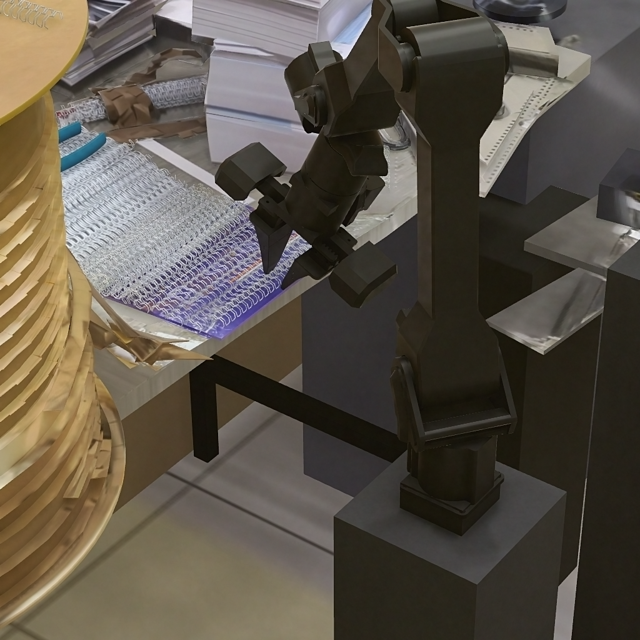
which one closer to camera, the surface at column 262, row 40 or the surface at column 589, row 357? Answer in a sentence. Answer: Pretty sure it's the surface at column 262, row 40.
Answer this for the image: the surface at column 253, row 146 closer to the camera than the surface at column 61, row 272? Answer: No
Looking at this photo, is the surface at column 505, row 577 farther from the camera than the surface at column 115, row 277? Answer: No
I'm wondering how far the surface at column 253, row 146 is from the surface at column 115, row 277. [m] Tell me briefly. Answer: About 0.19m apart.
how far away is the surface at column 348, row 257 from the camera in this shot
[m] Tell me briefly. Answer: 1.71m, roughly.
